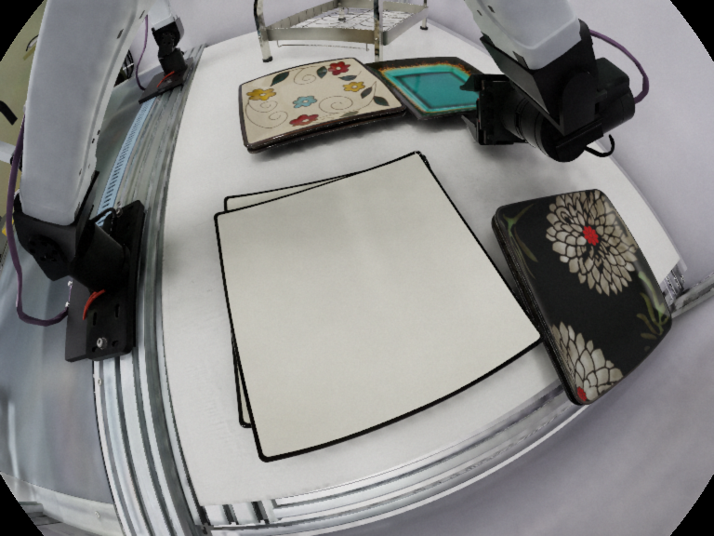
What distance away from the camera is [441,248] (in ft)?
0.76

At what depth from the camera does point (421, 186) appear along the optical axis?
260 mm

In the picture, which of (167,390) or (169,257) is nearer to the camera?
(167,390)

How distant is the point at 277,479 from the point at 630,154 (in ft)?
2.20

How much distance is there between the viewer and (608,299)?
0.677ft

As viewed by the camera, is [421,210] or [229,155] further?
[229,155]

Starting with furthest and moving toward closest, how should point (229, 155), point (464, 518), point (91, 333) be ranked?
point (229, 155) → point (91, 333) → point (464, 518)

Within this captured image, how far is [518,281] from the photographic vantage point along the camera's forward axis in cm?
21.2

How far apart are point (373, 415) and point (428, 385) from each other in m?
0.04

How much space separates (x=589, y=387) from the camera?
16.0 centimetres

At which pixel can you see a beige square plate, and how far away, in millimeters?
(311,100), 354 millimeters

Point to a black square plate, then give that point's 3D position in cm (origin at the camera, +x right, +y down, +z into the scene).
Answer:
[574,305], at (20.0, 3.5, 20.6)

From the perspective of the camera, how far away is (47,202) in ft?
0.35

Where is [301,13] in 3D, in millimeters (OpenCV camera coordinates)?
(-139, -641, 503)

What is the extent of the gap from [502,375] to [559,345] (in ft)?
0.18

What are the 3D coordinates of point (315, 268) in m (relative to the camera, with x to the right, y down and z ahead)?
(-0.034, 0.000, 0.231)

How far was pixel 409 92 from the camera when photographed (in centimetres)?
37.4

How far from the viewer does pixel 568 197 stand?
246mm

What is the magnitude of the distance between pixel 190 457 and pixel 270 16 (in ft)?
3.77

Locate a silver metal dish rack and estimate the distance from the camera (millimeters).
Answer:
(324,33), 412 millimeters

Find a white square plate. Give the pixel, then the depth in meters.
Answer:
(381, 258), 0.234 meters
